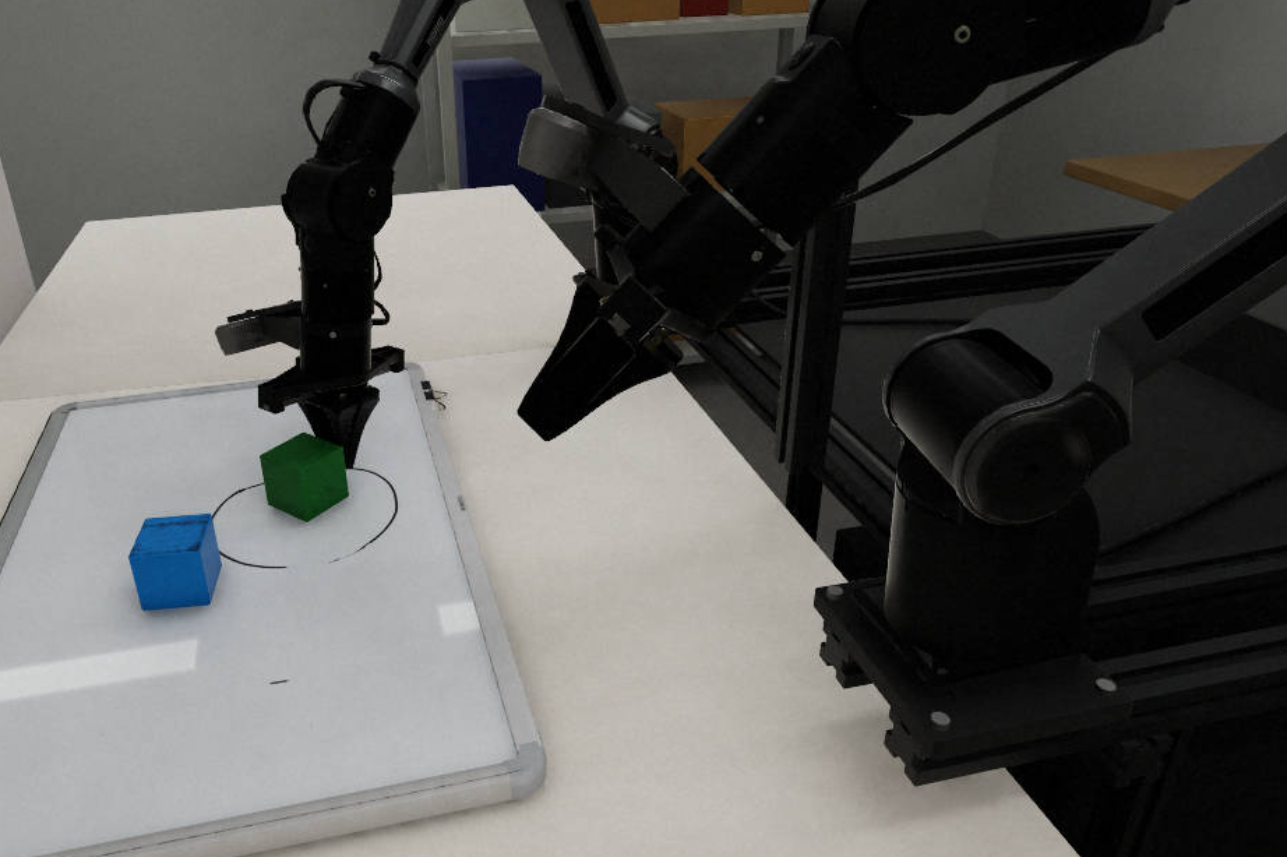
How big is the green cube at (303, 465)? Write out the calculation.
Real size ~ 7.2 cm
Opposite edges: (298, 435), (312, 519)
Size in pixels = sqrt((312 - 298)**2 + (519 - 435)**2) = 85 px
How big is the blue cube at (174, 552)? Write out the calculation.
Real size ~ 6.6 cm
Opposite edges: (171, 516), (179, 608)
Size in pixels = sqrt((179 - 171)**2 + (608 - 516)**2) = 92 px
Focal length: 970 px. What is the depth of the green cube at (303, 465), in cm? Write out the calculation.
Depth = focal length * real size / size in pixels = 970 * 7.2 / 85 = 82.2 cm
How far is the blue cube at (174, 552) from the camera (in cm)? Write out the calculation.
Depth = focal length * real size / size in pixels = 970 * 6.6 / 92 = 69.6 cm
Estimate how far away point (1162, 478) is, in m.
0.743
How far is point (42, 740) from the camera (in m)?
0.580
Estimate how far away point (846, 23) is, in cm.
38.3
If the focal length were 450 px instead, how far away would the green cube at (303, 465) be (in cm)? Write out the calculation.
Depth = focal length * real size / size in pixels = 450 * 7.2 / 85 = 38.1 cm
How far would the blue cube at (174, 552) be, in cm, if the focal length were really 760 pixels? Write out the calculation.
Depth = focal length * real size / size in pixels = 760 * 6.6 / 92 = 54.5 cm
